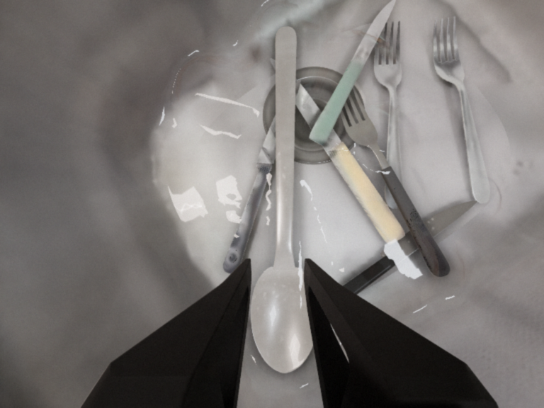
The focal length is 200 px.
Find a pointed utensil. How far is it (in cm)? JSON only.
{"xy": [376, 26], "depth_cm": 18.0}
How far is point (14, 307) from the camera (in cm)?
8.5
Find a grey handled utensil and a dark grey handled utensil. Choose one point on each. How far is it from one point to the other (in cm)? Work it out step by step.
Grey handled utensil: at (228, 264), depth ≈ 17.4 cm
Dark grey handled utensil: at (445, 269), depth ≈ 15.8 cm
Offset across the image ≈ 17.5 cm
Depth offset = 17.4 - 15.8 = 1.6 cm
Straight-line distance = √(offset across the image² + depth offset²) = √(17.5² + 1.6²) = 17.6 cm
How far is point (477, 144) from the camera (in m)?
0.175
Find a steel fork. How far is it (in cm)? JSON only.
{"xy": [472, 144], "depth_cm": 17.5}
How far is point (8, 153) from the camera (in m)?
0.108
